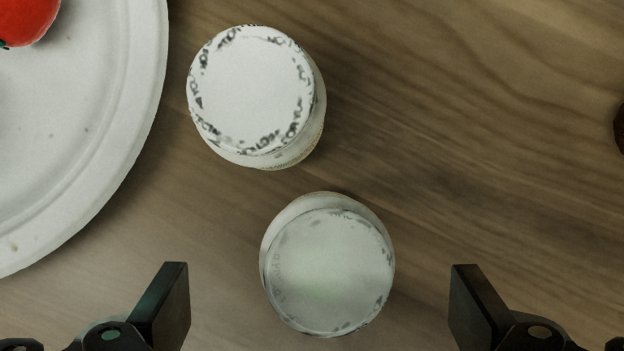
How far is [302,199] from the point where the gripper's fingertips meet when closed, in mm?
27

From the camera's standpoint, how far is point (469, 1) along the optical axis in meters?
0.25

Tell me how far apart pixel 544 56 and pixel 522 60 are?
0.01m

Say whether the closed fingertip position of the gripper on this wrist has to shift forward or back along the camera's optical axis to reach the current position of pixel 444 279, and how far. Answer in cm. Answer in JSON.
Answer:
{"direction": "forward", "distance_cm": 7.1}

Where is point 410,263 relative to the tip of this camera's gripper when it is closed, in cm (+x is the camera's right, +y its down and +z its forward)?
(4.2, 0.7, 7.1)

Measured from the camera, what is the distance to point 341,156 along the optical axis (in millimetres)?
253

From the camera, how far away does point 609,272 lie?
0.25 metres

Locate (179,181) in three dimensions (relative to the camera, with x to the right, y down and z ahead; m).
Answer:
(-0.059, 0.003, 0.253)

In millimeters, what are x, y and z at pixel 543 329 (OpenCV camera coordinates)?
(51, 34, 124)

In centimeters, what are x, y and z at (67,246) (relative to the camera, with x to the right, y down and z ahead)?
(-10.9, 3.2, 25.3)

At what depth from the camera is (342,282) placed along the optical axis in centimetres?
17.0

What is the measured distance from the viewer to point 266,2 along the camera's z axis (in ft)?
0.83

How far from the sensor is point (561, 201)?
0.827 ft

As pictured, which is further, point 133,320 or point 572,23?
point 572,23

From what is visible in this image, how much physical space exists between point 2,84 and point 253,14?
0.12 metres

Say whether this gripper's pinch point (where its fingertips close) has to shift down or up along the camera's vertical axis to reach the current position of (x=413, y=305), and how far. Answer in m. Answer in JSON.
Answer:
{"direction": "down", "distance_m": 0.025}

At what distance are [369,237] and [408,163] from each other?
91 millimetres

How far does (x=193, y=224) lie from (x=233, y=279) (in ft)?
0.10

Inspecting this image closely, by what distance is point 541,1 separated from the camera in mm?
253

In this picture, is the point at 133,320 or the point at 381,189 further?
the point at 381,189

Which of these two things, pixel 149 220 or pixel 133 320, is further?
pixel 149 220

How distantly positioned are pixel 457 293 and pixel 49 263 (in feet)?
0.60

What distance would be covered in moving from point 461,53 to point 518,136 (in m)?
0.04

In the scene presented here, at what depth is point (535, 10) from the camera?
25.3cm

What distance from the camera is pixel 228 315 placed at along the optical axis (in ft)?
0.83
